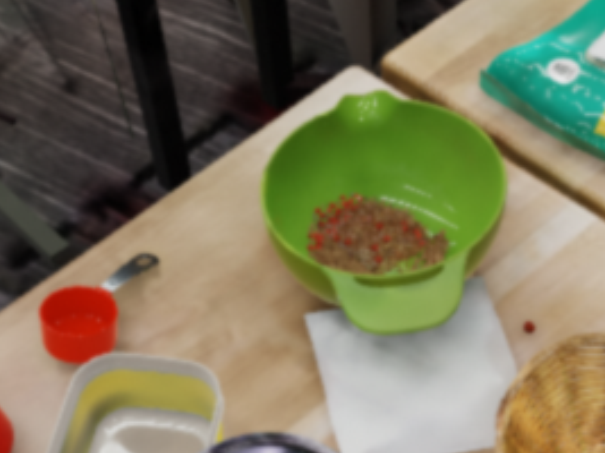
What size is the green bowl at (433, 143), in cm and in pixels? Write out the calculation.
Physical span ≈ 19.1 cm
Opposite edges: (276, 147), (482, 262)
Span in pixels = √((482 - 276)² + (262 - 147)²) = 236 px
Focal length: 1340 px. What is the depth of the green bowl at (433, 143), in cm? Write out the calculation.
Depth = focal length · physical span / span in pixels = 1340 · 19.1 / 236 = 108.4 cm
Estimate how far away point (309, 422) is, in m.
1.013
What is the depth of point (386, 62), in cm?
122.6
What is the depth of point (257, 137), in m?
1.192
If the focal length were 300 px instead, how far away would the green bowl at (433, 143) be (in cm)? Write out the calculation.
Depth = focal length · physical span / span in pixels = 300 · 19.1 / 236 = 24.3 cm
